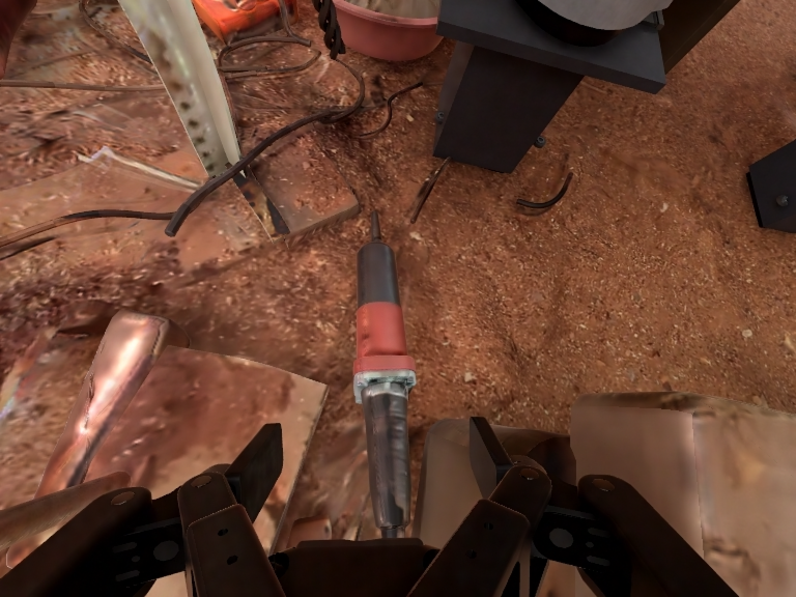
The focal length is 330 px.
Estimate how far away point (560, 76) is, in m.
0.384
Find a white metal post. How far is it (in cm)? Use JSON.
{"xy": [171, 54], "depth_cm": 27.7}
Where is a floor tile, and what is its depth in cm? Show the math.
Location: (308, 166)
Opposite edges: (280, 140), (325, 230)
Apparent size = √((325 − 280)² + (230 − 140)²) = 101 px
Real size ≈ 14.3 cm
Distance from the camera = focal length × real size / apparent size = 330 × 14.3 / 101 = 46.7 cm
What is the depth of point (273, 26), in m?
0.544
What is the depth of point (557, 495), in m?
0.095
